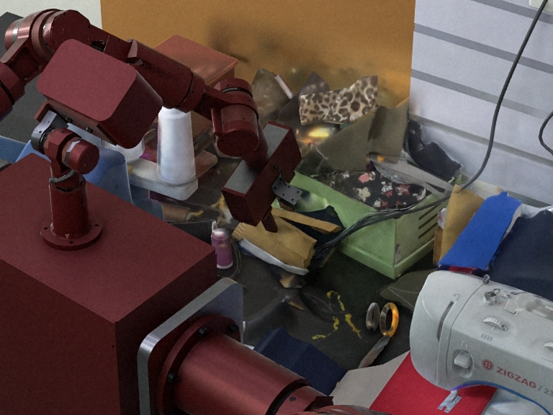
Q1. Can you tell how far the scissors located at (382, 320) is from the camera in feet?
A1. approximately 8.5 ft

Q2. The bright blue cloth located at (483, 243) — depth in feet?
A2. approximately 8.2 ft

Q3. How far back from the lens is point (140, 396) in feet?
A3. approximately 6.0 ft

